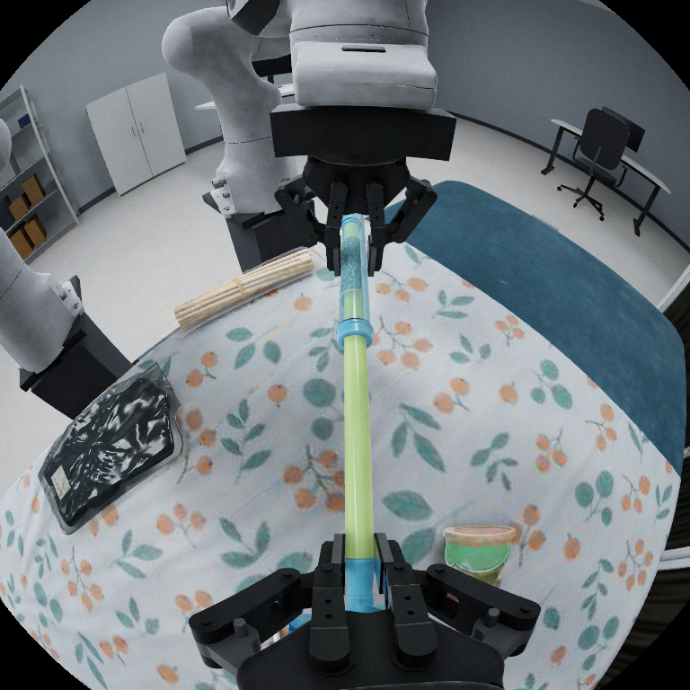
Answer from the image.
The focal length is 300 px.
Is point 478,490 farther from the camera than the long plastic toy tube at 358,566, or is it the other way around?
Point 478,490

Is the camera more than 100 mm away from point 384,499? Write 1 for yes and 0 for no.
1

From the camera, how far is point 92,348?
385 mm

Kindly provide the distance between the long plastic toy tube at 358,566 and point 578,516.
259 mm

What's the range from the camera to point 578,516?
208 mm

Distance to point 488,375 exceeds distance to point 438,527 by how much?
89 mm

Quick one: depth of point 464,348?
333 mm

